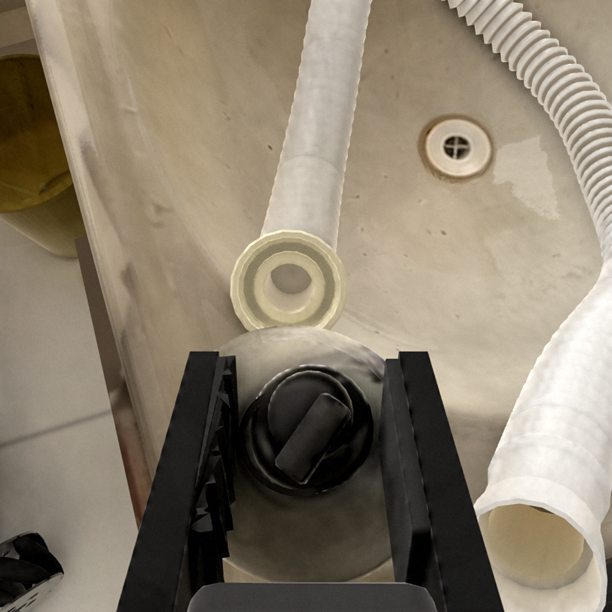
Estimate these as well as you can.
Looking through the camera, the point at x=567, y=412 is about 238mm away.
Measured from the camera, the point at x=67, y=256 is 1169mm away.
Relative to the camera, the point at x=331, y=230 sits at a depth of 338mm.
